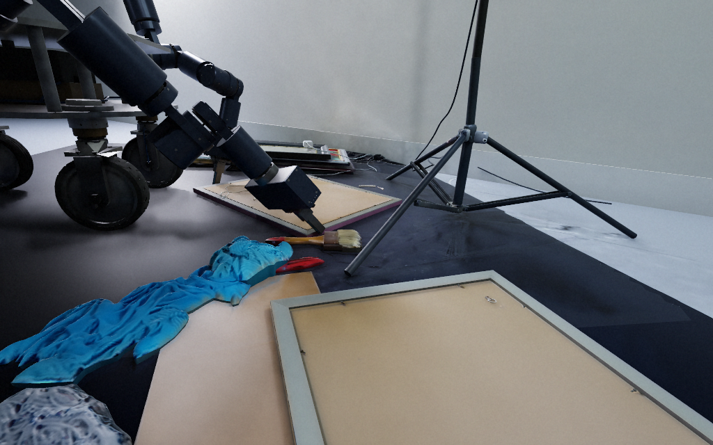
(1) Can you tell how far the red utility knife located at 288,267 is from the camera in cm? Roughly is fine. Say it as you would aloud.
Solution: sixty-two centimetres
(2) The crumpled turquoise rag located at 253,268 — depth in cm? Roughly is fine. Say it as you would aloud.
Solution: fifty-six centimetres
(3) If you measured from the camera, would the black tripod stand located at 468,135 or the blue rag located at 153,326 be closer?
Solution: the blue rag
(4) Distance from camera: which is greater, the paint brush located at 346,239 or pixel 136,423?
Solution: the paint brush located at 346,239
(5) What's the as-the-crow-flies distance from the crumpled turquoise rag located at 253,268 to pixel 576,398 in cm? Roughly is fine. Say it as you would aloud.
Solution: forty-seven centimetres
(6) In this image, is pixel 674,53 over 60 centimetres away from the camera? Return a boolean.
Solution: true
(7) Check which of pixel 517,210 and pixel 448,431 is farther from the camera.
Solution: pixel 517,210
